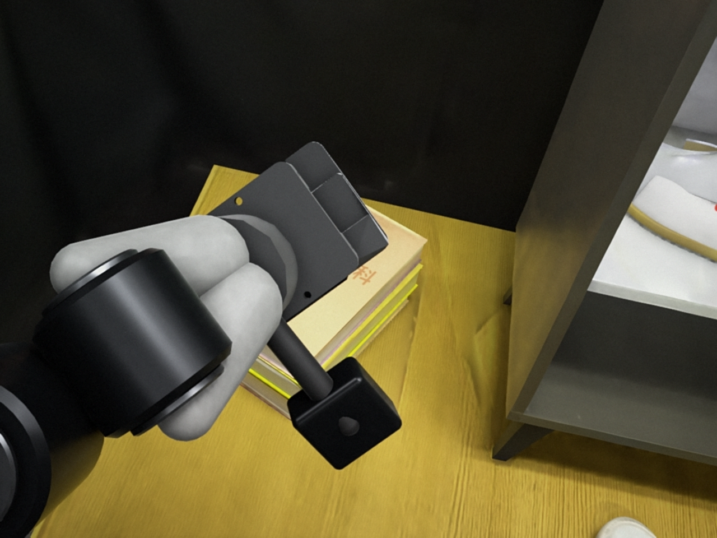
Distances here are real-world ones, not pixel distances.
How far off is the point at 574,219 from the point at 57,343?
0.60 m

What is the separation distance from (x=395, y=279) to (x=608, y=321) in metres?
0.27

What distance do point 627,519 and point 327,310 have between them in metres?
0.41

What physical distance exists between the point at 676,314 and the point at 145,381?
0.89 m

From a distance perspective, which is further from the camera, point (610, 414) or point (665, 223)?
point (610, 414)

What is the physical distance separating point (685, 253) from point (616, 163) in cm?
17.8

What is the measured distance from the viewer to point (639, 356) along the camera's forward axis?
98.0 cm

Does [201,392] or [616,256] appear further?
[616,256]

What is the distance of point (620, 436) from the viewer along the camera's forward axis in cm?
89.6

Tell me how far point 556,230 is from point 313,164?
0.50m

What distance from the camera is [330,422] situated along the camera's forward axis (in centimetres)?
39.8

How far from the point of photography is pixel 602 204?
704mm

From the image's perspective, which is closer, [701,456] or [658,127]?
[658,127]

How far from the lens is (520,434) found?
96.5 cm

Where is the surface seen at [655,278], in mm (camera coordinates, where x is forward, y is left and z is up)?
(779, -279, -9)

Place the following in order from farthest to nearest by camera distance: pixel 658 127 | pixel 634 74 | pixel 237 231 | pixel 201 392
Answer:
pixel 634 74, pixel 658 127, pixel 237 231, pixel 201 392

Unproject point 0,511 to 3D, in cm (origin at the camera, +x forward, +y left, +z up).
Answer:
(26.2, 11.3, -7.7)

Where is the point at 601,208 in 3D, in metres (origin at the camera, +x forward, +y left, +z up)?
(0.705, -0.207, 0.051)

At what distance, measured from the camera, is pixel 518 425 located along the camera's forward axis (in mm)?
964

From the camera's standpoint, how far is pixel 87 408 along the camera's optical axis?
297mm

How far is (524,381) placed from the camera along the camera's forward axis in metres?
0.86

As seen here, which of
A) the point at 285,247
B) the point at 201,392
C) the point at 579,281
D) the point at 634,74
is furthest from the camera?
the point at 579,281

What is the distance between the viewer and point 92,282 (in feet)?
0.94
